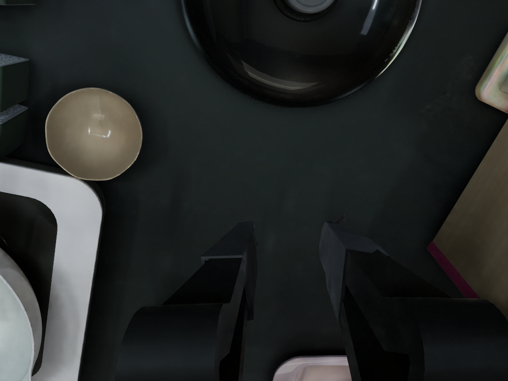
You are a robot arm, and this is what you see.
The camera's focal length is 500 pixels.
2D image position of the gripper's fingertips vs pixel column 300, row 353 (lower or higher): Higher.
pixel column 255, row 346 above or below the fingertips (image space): Below.
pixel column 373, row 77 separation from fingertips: 0.13 m.
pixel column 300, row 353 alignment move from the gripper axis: Right: 0.02 m and down: 0.15 m.
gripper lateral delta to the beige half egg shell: Left: 0.09 m.
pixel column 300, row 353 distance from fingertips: 0.19 m.
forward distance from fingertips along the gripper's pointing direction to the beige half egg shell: 0.11 m.
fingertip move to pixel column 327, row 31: Right: 0.02 m, up: 0.05 m and forward: 0.11 m.
